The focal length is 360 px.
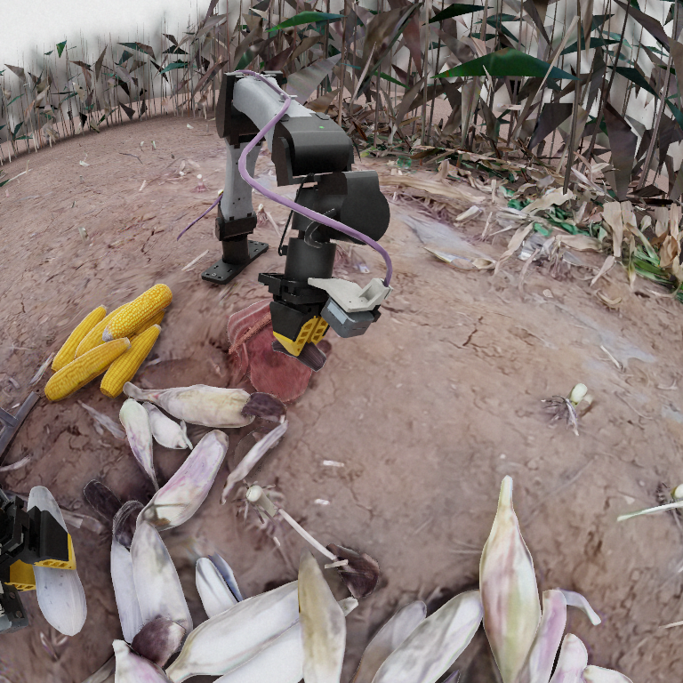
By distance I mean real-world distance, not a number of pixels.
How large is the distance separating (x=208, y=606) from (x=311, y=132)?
0.54 m

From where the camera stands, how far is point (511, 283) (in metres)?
0.93

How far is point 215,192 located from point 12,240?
1.02m

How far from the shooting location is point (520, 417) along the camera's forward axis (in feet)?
1.73

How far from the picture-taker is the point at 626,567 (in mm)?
303

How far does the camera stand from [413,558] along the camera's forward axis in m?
0.40

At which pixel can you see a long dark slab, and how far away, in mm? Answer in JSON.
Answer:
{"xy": [96, 497], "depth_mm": 403}

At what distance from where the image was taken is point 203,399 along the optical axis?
0.50m

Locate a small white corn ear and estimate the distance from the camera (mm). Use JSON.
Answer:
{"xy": [168, 437], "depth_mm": 481}

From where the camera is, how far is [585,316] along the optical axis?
2.802ft

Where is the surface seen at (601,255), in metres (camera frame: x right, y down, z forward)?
(0.993, -0.328, 1.078)

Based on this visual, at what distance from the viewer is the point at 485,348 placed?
673 millimetres

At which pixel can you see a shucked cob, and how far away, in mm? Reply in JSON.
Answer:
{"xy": [81, 373], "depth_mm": 542}

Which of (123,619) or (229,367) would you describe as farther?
(229,367)

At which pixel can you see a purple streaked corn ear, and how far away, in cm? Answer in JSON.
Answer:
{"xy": [206, 467], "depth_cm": 45.0}

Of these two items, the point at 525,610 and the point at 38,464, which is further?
the point at 38,464

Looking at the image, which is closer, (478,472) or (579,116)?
(478,472)

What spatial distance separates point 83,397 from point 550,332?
3.447 ft

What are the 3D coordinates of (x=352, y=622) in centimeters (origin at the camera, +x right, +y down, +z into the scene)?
(1.3, 32.8, 32.5)

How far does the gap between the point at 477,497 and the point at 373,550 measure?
160 millimetres

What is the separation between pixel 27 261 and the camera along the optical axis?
939mm

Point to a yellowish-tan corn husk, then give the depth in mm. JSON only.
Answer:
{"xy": [318, 599], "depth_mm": 294}

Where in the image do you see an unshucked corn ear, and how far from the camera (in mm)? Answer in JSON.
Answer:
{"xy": [514, 566], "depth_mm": 309}
